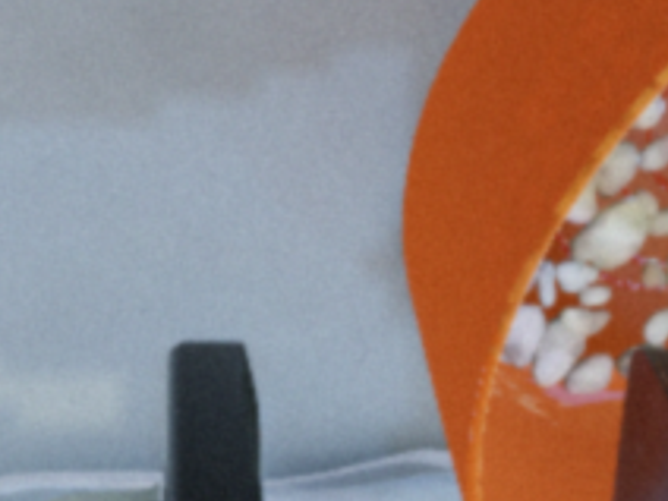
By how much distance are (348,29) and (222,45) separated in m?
0.02

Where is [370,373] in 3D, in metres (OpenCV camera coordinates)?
(0.005, 0.017, 0.241)

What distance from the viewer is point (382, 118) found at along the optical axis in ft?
0.71

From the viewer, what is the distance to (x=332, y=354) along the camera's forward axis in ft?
0.78

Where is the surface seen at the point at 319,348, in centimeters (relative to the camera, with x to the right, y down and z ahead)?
(-0.2, 1.3, 23.5)

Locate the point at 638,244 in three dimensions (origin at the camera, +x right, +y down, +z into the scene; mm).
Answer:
(40, -1, 241)

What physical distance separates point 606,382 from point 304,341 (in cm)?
4.8

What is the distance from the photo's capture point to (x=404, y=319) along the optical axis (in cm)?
23.8

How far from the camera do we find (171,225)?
0.22 m

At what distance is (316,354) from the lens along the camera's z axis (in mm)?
236

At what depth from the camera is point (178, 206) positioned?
0.704ft

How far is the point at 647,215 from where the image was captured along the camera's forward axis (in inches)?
9.45

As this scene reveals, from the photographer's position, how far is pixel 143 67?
202 millimetres

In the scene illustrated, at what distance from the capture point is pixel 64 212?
8.24 inches
